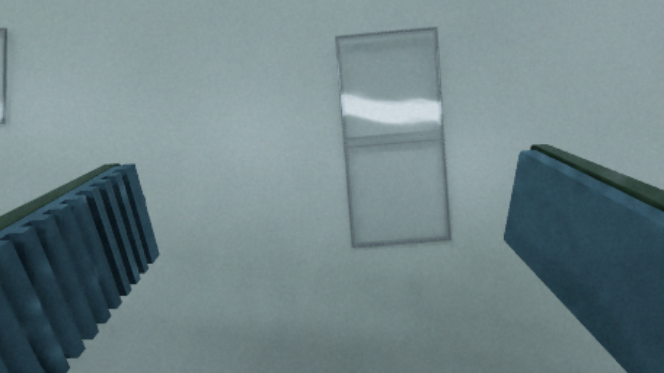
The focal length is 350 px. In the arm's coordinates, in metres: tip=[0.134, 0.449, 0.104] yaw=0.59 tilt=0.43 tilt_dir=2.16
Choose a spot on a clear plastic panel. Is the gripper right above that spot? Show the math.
Clear plastic panel: pixel (382, 85)
Where the gripper would land: (327, 206)
Gap right in the image ~ 0.029 m
Gap up in the image ~ 0.060 m
Image right, in the arm's axes = (cos(yaw), sin(yaw)) = (cos(0.59), sin(0.59)) = (0.831, 0.556)
Image up, in the arm's axes = (-sin(yaw), cos(yaw)) = (-0.556, 0.831)
Move = gap right * image right + gap up * image up = 0.029 * (0.831, 0.556) + 0.060 * (-0.556, 0.831) = (-0.009, 0.066) m
New position = tip + move = (0.134, 0.449) + (-0.009, 0.066) = (0.125, 0.515) m
Distance to move = sqrt((-0.009)**2 + 0.066**2) = 0.067 m
Lined up (within 0.02 m)? 0.067 >= 0.02, so no
